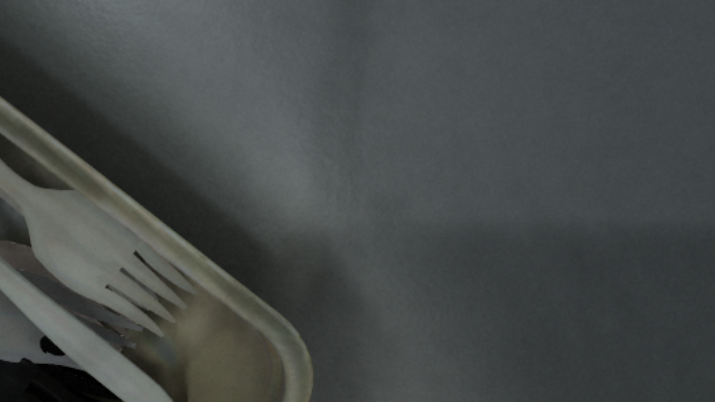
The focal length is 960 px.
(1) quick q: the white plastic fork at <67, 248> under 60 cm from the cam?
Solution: yes
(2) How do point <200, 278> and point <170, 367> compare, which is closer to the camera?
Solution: point <200, 278>
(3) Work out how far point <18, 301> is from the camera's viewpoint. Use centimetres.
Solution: 27.0 cm
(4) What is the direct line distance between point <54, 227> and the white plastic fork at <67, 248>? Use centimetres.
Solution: 0.7 cm
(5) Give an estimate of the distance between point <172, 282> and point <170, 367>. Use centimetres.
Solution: 3.6 cm
